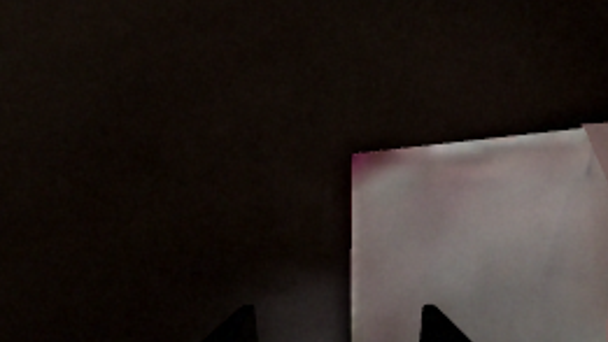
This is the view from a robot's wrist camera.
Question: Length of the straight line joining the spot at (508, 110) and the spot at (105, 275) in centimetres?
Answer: 16.9

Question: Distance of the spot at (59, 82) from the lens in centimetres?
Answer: 15.8

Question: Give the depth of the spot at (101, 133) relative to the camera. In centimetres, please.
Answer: 15.9

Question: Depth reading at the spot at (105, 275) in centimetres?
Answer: 16.2

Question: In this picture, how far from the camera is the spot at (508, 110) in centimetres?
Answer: 17.0

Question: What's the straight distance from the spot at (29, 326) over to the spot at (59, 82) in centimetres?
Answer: 8.3

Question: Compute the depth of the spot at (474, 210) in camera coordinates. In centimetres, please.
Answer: 16.6

